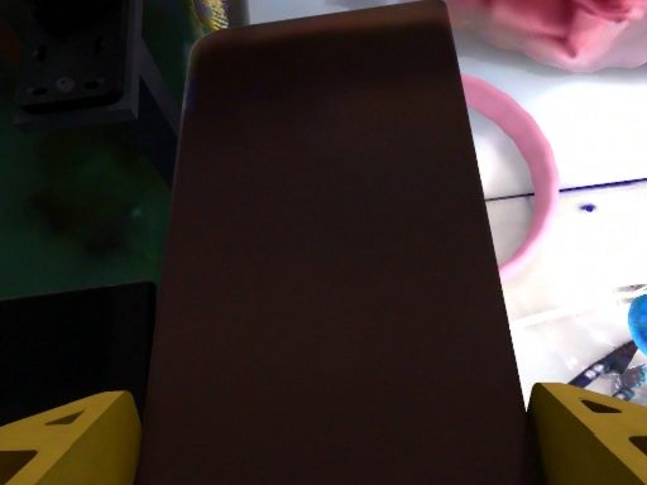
Which is closer: point [386, 96], point [554, 267]?
point [386, 96]

From where the camera stands, is point [641, 182] or point [356, 15] closer?
point [356, 15]

Give the 3D distance separating point [641, 182] and point [62, 427]. I need it in cm. No need to be exact. Digits only.
32

If I drew a straight line from point [554, 267] to point [608, 310], how long would it be (cm)? No need to be exact. Digits only.
4

Quick one: point [78, 315] nearer the lens than point [608, 310]? Answer yes or no.
no

What distance is point [62, 427] from the camera at (cm)? No need to be exact. Digits only.
8

How far from point [356, 15] is point [78, 315] (cm)? No need to be exact. Digits only.
57

